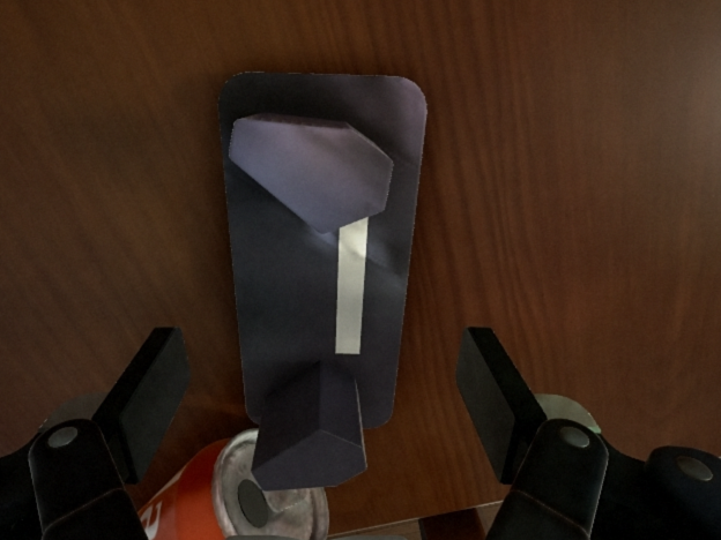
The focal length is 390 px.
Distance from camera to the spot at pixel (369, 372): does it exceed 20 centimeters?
No.
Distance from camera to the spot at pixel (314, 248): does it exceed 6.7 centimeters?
Yes.
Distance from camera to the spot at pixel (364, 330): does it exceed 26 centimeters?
No.
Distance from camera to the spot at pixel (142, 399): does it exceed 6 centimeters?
Yes.
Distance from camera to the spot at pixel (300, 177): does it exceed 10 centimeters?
No.
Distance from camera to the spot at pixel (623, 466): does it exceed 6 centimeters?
Yes.
